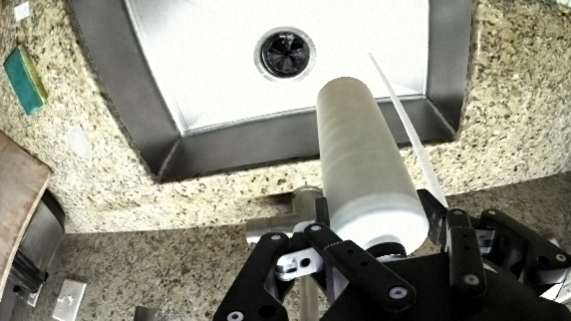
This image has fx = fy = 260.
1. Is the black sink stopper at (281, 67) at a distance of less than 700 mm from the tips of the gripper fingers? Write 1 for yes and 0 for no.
1
